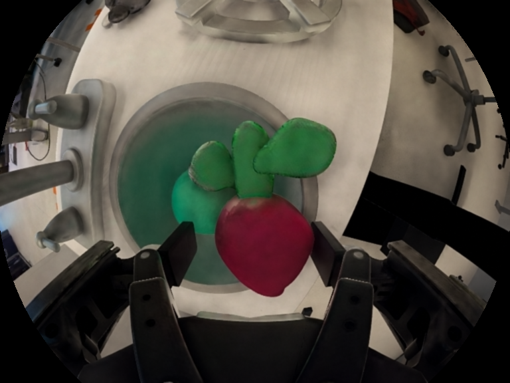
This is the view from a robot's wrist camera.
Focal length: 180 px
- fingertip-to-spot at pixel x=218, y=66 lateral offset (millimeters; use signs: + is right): -21
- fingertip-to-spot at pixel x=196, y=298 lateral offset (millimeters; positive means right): -53
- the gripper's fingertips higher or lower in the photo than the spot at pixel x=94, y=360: higher
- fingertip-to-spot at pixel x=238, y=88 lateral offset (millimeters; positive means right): -8
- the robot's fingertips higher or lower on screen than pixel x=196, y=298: higher
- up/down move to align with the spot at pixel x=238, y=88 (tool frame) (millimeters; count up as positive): 91
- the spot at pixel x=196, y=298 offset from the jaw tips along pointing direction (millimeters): 7
